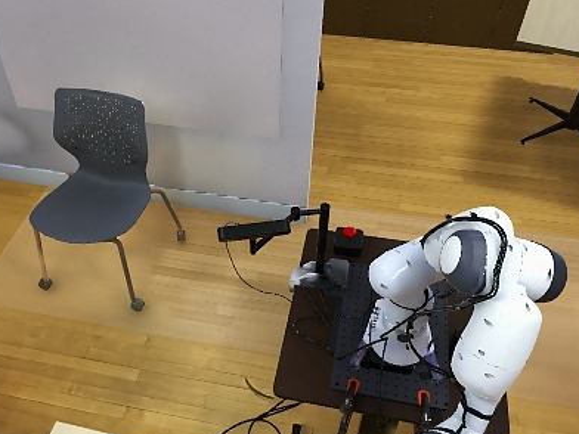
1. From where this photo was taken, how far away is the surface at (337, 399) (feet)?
5.1 feet
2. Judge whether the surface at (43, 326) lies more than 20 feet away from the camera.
no
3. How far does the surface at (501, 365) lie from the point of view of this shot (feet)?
3.3 feet
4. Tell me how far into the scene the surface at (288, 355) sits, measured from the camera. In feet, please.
5.4 feet
